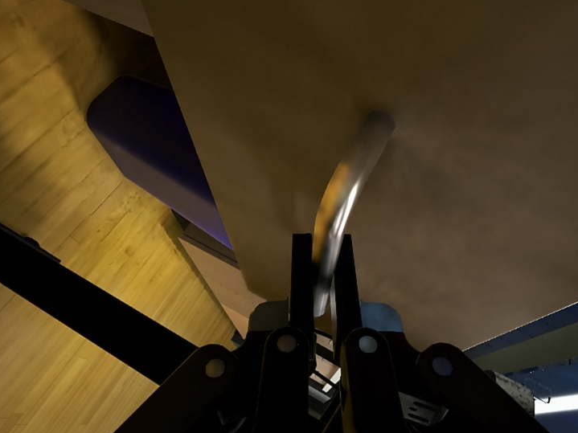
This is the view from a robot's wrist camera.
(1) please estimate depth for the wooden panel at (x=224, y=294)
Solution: 187.4 centimeters
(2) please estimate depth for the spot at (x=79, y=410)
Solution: 150.5 centimeters
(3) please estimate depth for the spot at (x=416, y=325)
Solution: 20.9 centimeters
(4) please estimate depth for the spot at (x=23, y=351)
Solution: 109.8 centimeters
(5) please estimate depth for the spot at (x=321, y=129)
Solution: 11.5 centimeters
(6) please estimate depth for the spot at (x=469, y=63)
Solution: 7.5 centimeters
